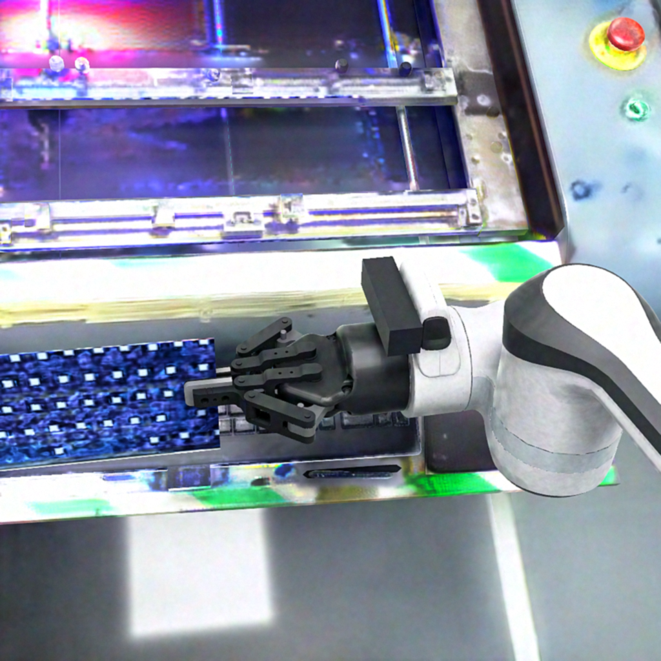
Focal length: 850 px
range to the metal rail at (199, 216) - 32.9 inches
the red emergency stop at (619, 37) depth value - 34.7 inches
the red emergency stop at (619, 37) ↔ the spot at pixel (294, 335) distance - 19.0 inches
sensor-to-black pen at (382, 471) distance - 35.5 inches
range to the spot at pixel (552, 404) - 22.6 inches
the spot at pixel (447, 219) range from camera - 34.5 inches
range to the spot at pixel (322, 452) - 35.5 inches
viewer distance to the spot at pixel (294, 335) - 28.1 inches
